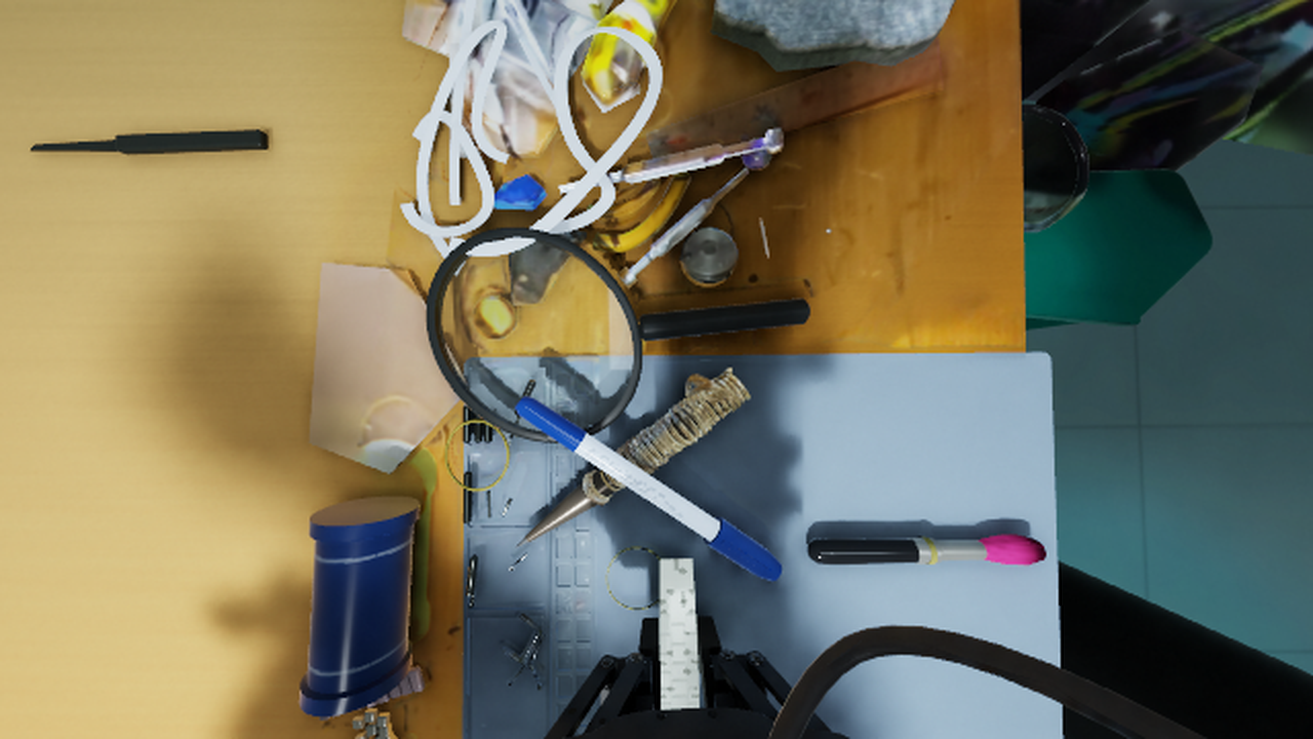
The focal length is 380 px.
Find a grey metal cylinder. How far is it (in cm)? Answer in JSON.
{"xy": [712, 245], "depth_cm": 17.9}
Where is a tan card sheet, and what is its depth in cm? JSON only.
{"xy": [376, 356], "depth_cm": 18.4}
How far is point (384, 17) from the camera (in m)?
0.192
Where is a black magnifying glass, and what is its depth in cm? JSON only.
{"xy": [503, 354], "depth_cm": 17.0}
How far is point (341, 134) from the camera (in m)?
0.190
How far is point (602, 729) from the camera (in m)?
0.107
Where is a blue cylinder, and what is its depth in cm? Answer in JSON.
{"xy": [360, 577], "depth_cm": 15.1}
